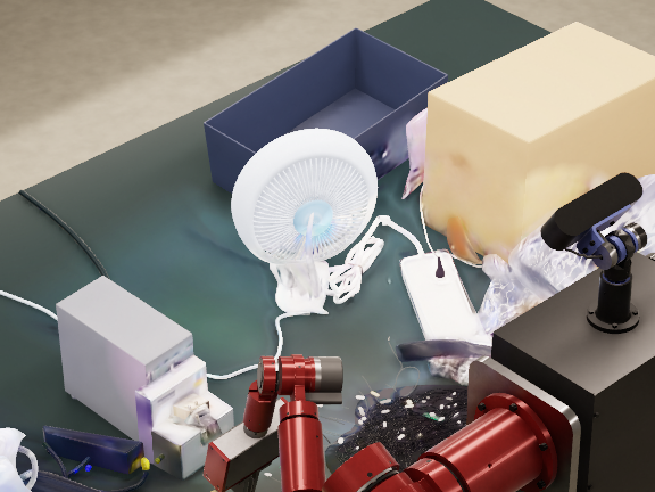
Q: If I drew a straight line from the white desk fan near [325, 181] to the light grey box near [175, 410], how long would it be? Reply in plain English.
A: ~0.54 metres
Q: How far back from the lens is the spot at [299, 215]? Reply in plain English.
A: About 3.72 metres.
Q: From where this photo was taken, how far away is the light grey box near [175, 410]? Reply in plain English.
A: 3.41 metres from the camera.
Q: quick q: the spot at [324, 195] under 1.9 metres from the cam?
A: Nope
Q: Tell me how far into the scene the bendy dark hose near [52, 214] sits, measured from the camera. Reply in plain English.
A: Maybe 4.03 metres.
Q: Report the point-to-point distance between the bendy dark hose near [52, 214] and the spot at [7, 450]. Reply in plain English.
A: My estimate is 0.83 metres.
Q: Tell me which of the spot at [7, 450] and the spot at [425, 185] sits nearer to the lens. Reply in plain English.
A: The spot at [7, 450] is closest.
Q: Can you tell if the spot at [520, 485] is closer to the camera than the spot at [547, 84]?
A: Yep
